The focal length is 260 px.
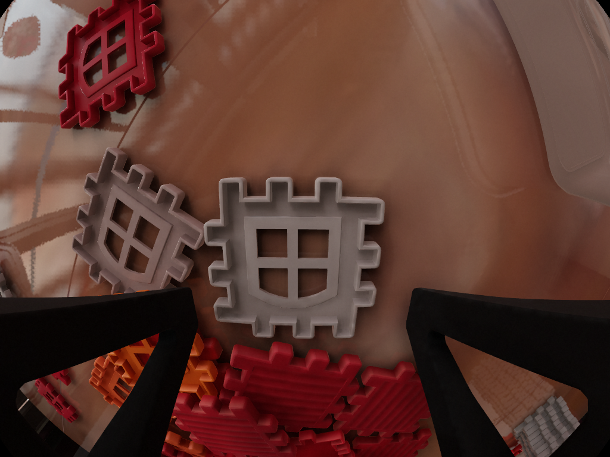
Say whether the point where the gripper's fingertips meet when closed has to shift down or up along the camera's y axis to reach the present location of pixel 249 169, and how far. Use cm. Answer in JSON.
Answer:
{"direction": "up", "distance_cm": 4.2}

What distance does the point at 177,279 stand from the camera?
7.8 cm

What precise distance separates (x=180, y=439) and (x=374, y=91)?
18.7 cm

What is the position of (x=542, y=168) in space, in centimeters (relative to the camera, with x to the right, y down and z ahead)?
(10.2, -2.6, 7.3)

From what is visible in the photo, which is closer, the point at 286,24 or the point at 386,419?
the point at 286,24

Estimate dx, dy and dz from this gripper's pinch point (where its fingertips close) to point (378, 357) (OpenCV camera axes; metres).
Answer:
(0.031, 0.029, 0.021)

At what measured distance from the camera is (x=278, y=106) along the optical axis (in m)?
0.07

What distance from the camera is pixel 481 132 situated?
0.07 m

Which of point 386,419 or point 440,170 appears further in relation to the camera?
point 386,419

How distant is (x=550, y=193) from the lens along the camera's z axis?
0.08m

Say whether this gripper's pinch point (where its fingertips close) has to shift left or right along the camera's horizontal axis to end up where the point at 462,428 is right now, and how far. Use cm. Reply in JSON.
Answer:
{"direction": "right", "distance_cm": 3.6}

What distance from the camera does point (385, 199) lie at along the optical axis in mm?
78

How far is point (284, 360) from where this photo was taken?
8.1 cm

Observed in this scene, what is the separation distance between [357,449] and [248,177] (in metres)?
0.16

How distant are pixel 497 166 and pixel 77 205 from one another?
0.17m

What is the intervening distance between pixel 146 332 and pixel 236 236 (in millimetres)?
41

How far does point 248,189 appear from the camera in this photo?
7.7 cm

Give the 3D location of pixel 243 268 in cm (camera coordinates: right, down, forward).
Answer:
(-2.0, 1.3, 8.1)

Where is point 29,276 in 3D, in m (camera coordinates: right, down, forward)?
(-0.167, 0.029, 0.087)

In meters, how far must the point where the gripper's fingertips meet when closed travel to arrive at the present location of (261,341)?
0.03

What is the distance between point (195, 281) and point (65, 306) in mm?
60

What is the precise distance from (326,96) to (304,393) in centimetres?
10.7

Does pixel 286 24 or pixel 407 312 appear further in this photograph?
pixel 407 312

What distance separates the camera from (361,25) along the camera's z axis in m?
0.06

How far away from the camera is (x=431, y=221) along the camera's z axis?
0.08 m
